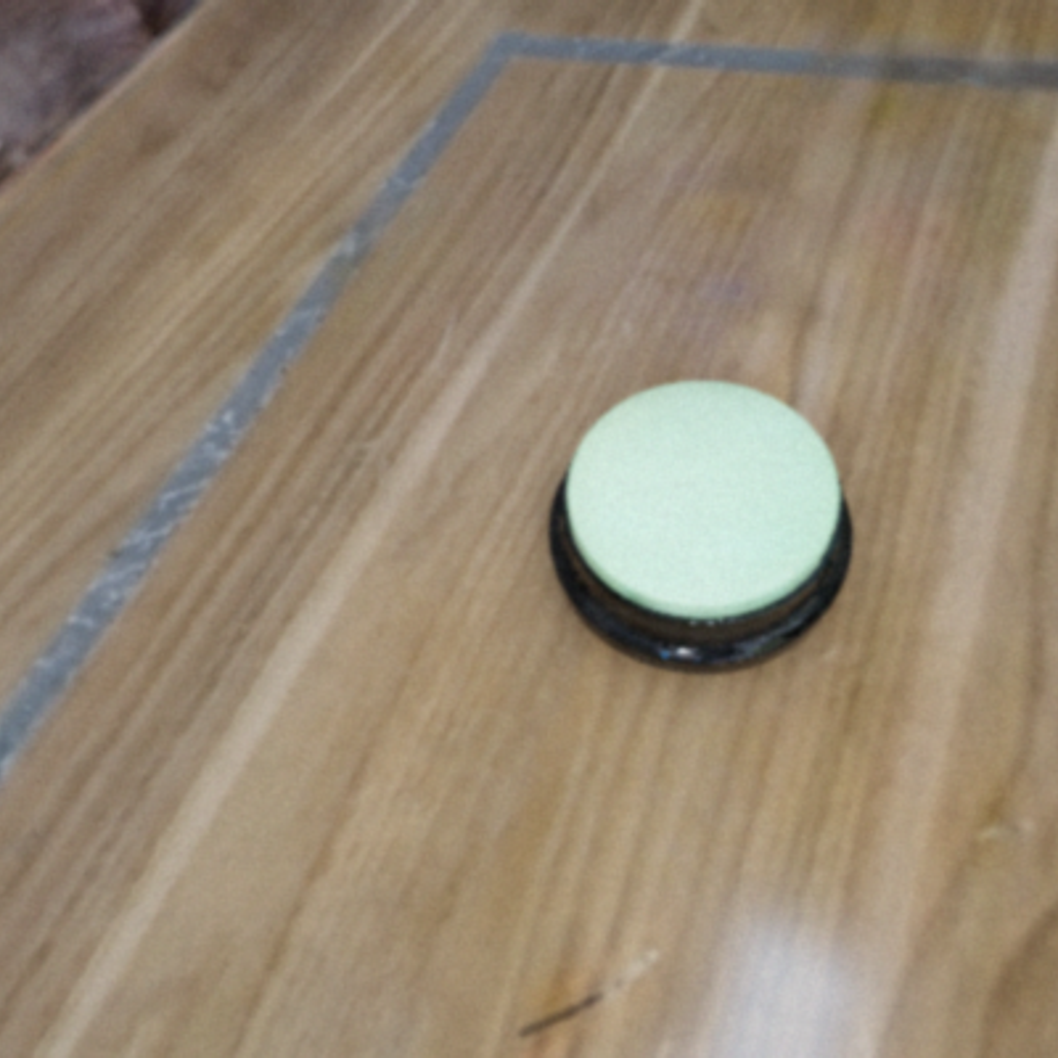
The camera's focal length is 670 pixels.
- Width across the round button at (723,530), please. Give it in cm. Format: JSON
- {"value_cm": 8.7}
